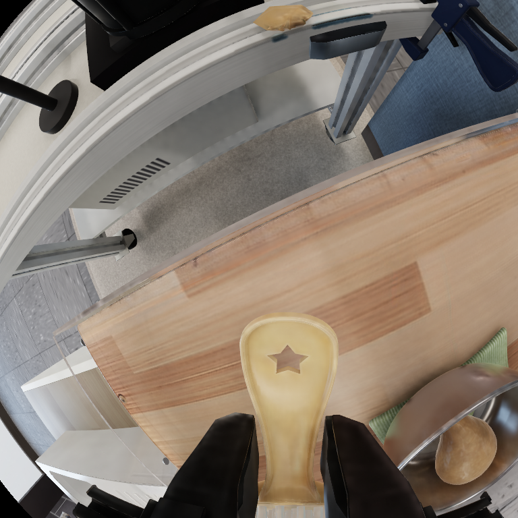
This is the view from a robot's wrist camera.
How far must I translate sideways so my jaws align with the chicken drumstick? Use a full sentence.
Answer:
The arm's lateral step to align the jaws with the chicken drumstick is 0.104m to the right.
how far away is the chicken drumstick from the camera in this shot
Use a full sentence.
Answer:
By my estimate, the chicken drumstick is 0.093m from the camera.
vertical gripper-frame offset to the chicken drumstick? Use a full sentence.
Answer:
For the arm to point straight at the chicken drumstick, its up/down shift in the gripper's own frame is 0.068m down.
